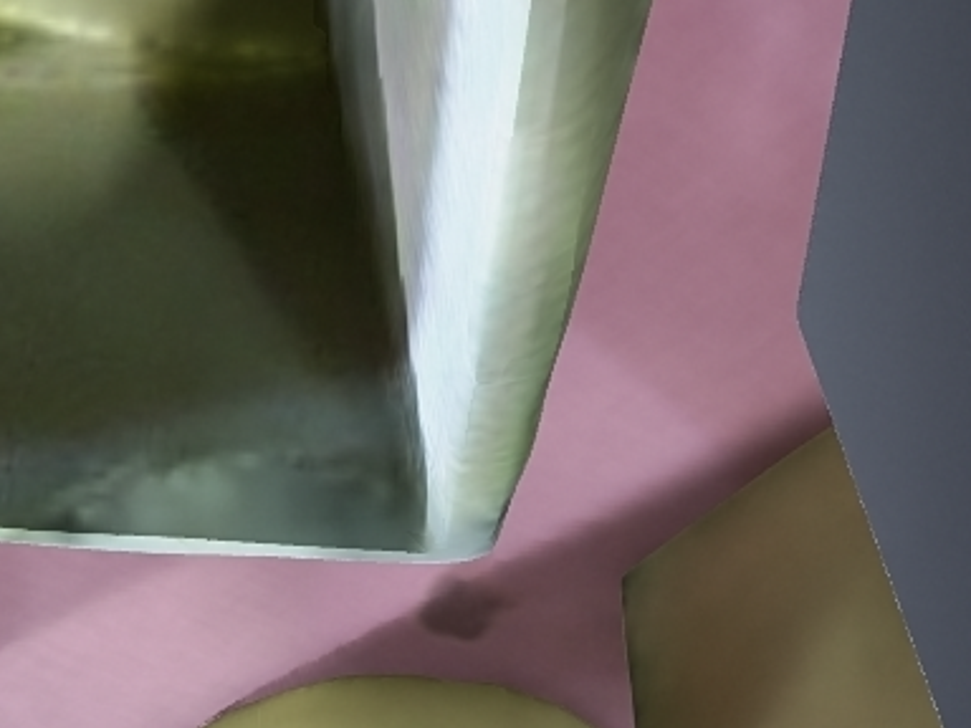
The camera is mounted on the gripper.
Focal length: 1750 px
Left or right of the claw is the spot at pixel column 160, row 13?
left
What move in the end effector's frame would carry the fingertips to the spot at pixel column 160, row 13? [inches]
left by 0.8, then down by 0.9, then forward by 2.5
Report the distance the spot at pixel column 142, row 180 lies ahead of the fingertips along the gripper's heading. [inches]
1.9
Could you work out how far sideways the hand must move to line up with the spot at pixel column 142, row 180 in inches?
left by 0.8
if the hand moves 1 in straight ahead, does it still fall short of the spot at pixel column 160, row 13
Yep
